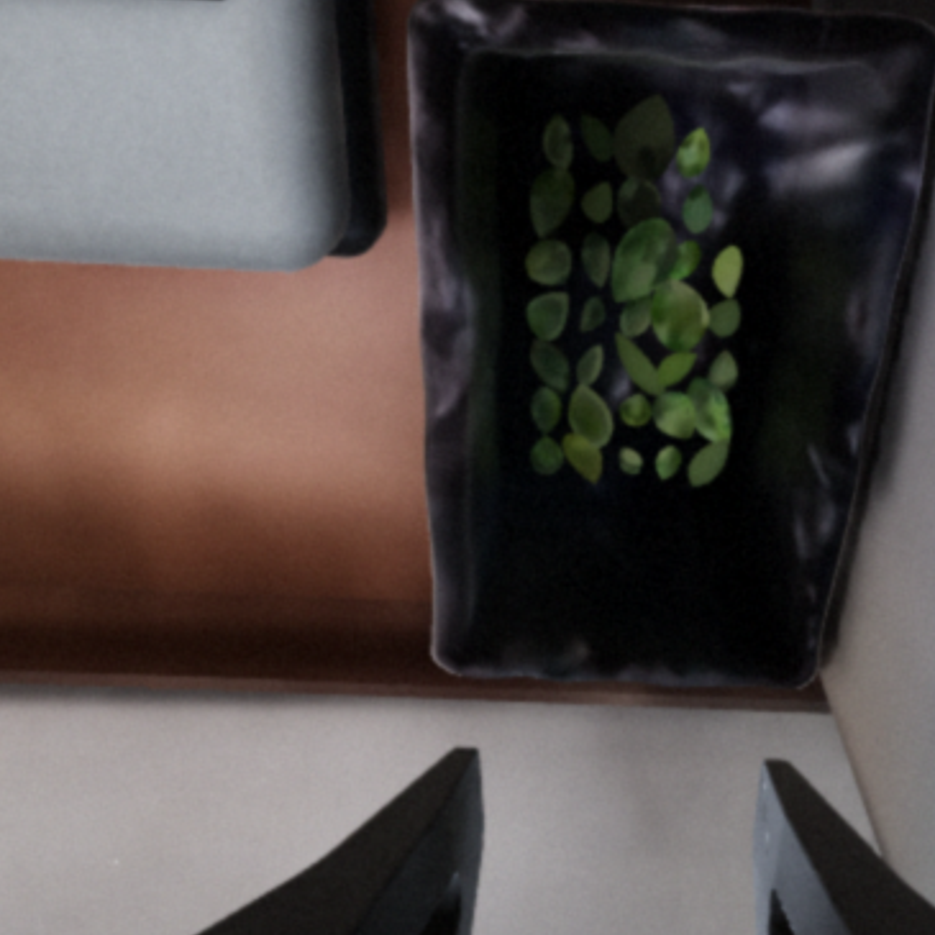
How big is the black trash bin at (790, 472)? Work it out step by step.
Actual size ~ 31.0 cm
Opposite edges: (635, 681), (678, 5)
Apparent size = sqrt((678 - 635)**2 + (681 - 5)**2) = 677 px
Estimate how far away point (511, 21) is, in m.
0.354
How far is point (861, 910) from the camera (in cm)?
7.3
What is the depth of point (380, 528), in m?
0.837
